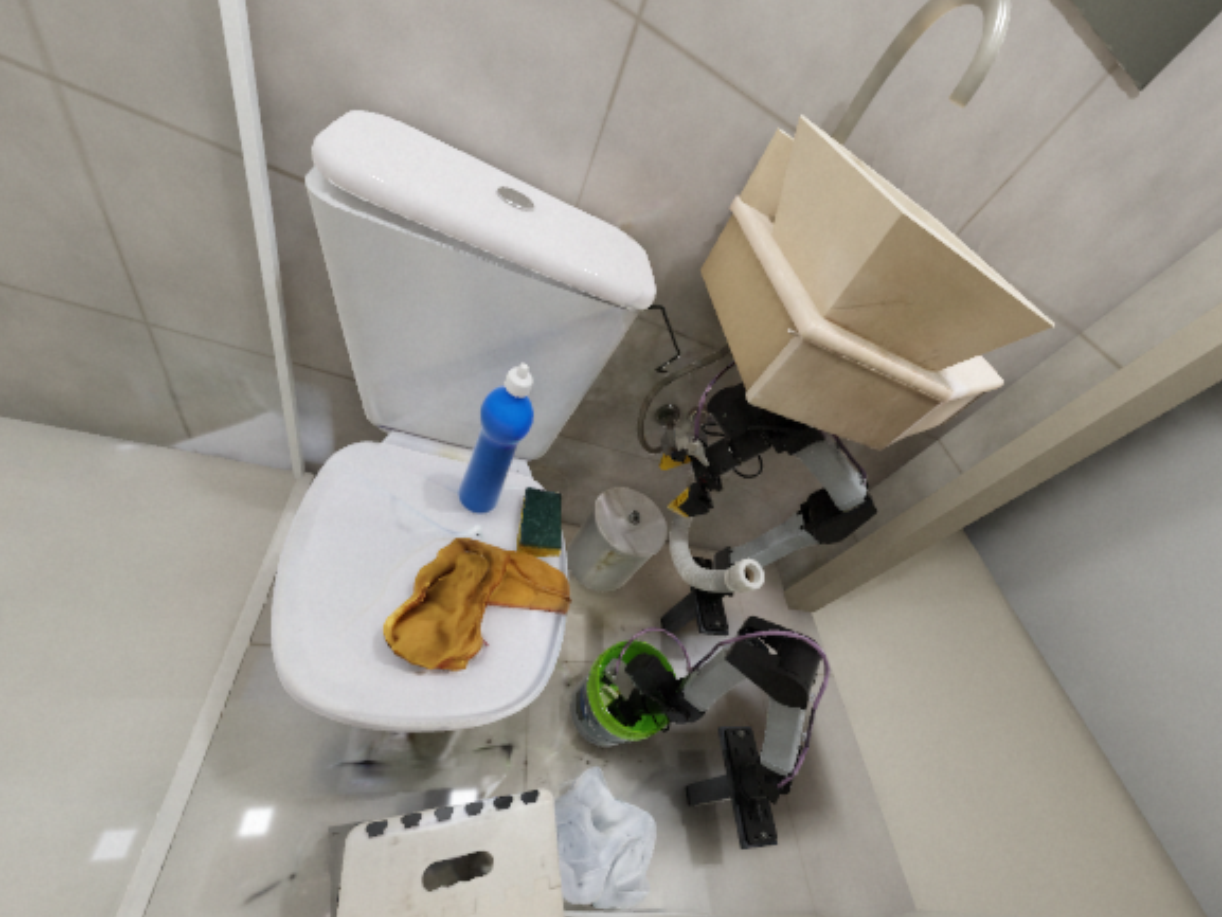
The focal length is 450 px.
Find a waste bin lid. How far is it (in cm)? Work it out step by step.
Pixel: (617, 515)
Edge pixels: (602, 493), (659, 550)
Size in pixels = sqrt((659 - 602)^2 + (550 - 493)^2) = 81 px
Real size ≈ 20.4 cm
Depth = focal length * real size / size in pixels = 450 * 20.4 / 81 = 113.3 cm
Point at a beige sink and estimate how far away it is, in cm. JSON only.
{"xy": [905, 316], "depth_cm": 51.4}
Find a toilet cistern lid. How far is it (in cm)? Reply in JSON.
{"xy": [596, 265], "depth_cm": 56.5}
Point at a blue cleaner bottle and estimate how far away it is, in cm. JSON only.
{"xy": [515, 416], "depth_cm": 54.4}
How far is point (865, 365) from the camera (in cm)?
54.5
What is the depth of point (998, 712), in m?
1.751
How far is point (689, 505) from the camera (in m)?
0.773
